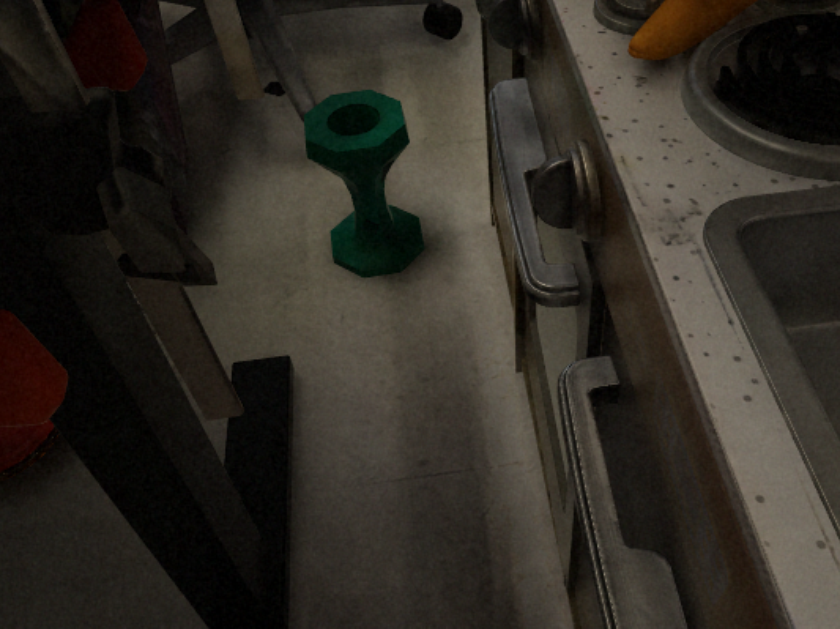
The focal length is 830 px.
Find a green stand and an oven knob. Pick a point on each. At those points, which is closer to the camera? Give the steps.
Green stand: at (361, 246), depth ≈ 115.1 cm
Oven knob: at (516, 29), depth ≈ 59.1 cm
Depths: 59.1 < 115.1
Closer: oven knob
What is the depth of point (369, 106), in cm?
105.3
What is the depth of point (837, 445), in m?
0.287
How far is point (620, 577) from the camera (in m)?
0.394
